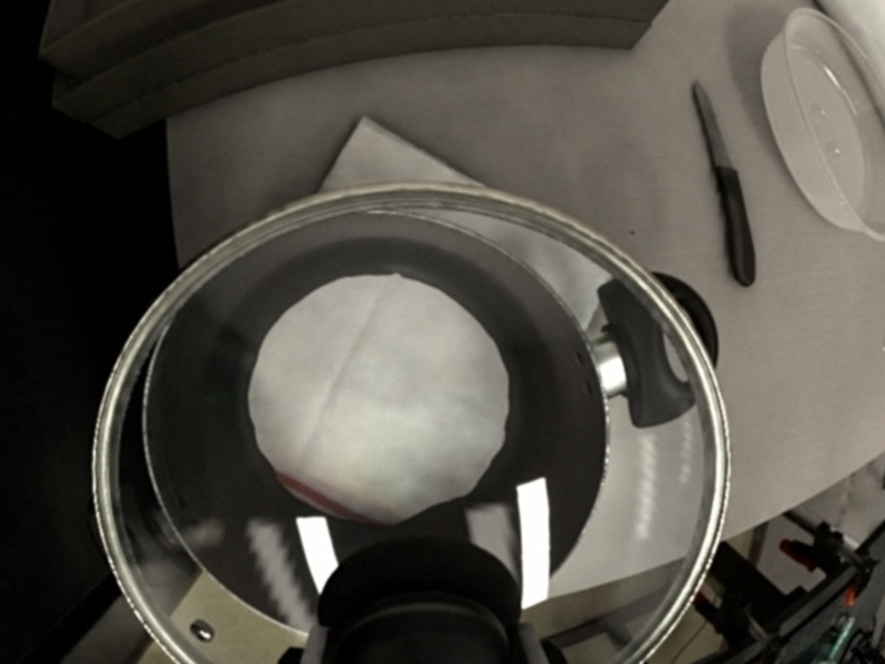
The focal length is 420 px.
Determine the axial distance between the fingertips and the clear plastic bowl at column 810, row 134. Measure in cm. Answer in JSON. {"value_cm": 13.9}
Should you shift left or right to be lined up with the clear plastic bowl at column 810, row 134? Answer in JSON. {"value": "right"}
